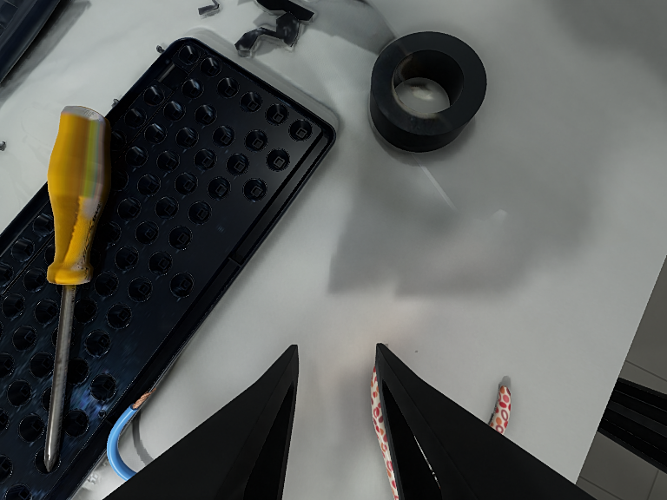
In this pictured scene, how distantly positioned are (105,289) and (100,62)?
17.2 centimetres

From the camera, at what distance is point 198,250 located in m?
0.141

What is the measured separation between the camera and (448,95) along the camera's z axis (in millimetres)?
153

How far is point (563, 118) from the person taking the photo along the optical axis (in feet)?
0.487

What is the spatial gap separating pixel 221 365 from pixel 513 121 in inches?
9.48

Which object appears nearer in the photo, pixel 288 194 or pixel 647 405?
pixel 288 194

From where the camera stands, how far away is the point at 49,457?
126 millimetres

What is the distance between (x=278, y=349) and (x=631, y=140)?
0.254 metres

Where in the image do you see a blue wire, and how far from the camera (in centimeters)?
(112, 453), 12.8 centimeters

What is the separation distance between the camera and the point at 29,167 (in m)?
0.167

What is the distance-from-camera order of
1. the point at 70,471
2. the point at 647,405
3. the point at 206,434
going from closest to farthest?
the point at 206,434, the point at 70,471, the point at 647,405

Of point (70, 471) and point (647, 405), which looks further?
point (647, 405)

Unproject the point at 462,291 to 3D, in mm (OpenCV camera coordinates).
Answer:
(77, 25, 140)

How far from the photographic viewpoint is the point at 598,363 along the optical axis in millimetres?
131

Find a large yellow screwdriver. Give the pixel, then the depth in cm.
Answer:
[83,130], 12.7 cm

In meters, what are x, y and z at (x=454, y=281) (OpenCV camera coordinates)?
(0.073, 0.019, 0.141)

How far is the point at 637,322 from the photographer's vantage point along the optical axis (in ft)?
0.433

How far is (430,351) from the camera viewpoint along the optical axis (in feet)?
0.448

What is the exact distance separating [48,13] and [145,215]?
0.180 meters
